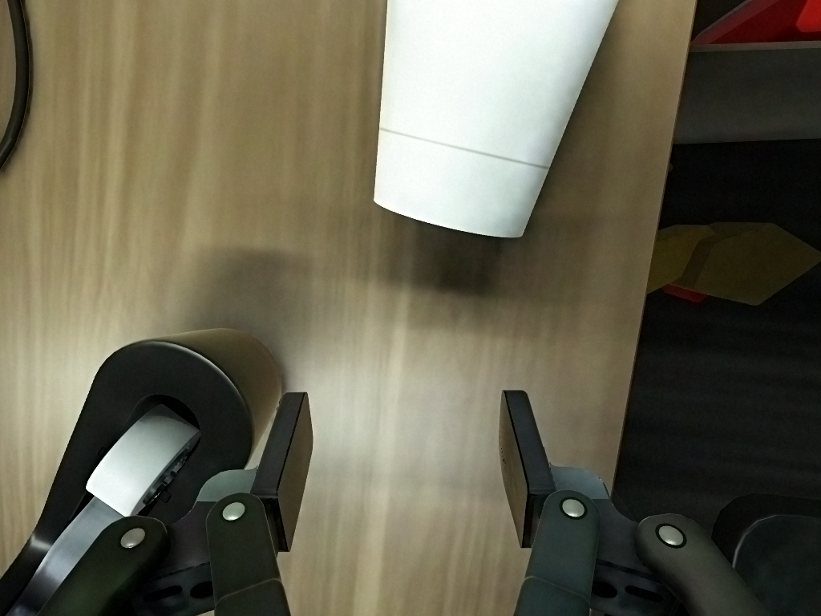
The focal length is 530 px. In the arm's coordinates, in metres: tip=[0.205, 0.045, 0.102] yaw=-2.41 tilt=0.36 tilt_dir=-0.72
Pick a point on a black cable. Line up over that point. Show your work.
Black cable: pixel (18, 99)
Where the gripper would land: (415, 340)
Gap right in the image ≈ -0.176 m
Gap up in the image ≈ 0.108 m
Image right, in the arm's axes = (cos(yaw), sin(yaw)) = (cos(-2.41), sin(-2.41)) = (-0.744, -0.668)
Image up, in the arm's axes = (-sin(yaw), cos(yaw)) = (0.668, -0.744)
Move = gap right × image right + gap up × image up = -0.176 × (-0.744, -0.668) + 0.108 × (0.668, -0.744) = (0.203, 0.037) m
Target = tip + move = (0.205, 0.045) + (0.203, 0.037) = (0.408, 0.082) m
Length of the move = √(0.203² + 0.037²) = 0.206 m
Lined up before the move (within 0.02 m)? 0.206 ≥ 0.02, so no
